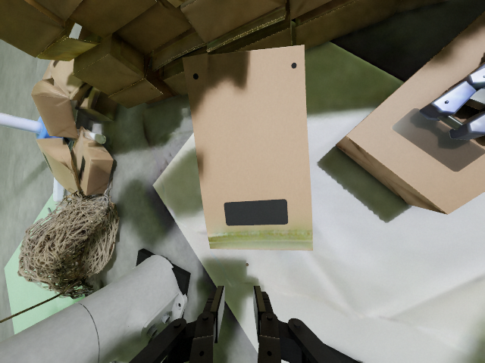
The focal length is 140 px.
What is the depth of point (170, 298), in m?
0.305
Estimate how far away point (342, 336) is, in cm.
22.6
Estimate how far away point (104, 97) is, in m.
0.433
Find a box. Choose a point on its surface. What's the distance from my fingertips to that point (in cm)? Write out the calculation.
Where the fingertips would meet: pixel (238, 298), depth ≈ 14.0 cm
Box: pixel (94, 167), depth ≈ 40.8 cm
Forward = object depth - fingertip depth = 40.8 - 14.0 = 26.8 cm
Right of the fingertips ≈ -42.7 cm
Down from the fingertips ≈ -15.9 cm
Total distance = sqrt(forward^2 + right^2 + down^2) = sqrt(26.8^2 + (-42.7)^2 + (-15.9)^2) = 52.9 cm
